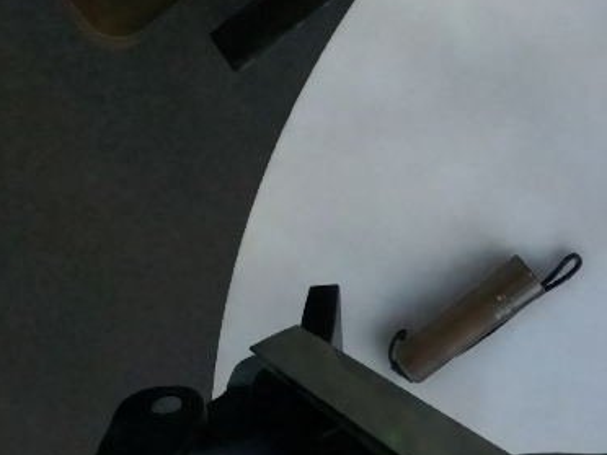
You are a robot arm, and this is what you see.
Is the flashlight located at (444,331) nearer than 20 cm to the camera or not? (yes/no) No
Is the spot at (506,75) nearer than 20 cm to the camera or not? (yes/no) No
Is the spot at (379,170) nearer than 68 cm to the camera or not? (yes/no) Yes
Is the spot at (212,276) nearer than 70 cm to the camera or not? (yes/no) No
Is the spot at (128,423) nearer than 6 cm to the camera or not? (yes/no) No
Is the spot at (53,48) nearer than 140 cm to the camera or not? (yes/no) Yes
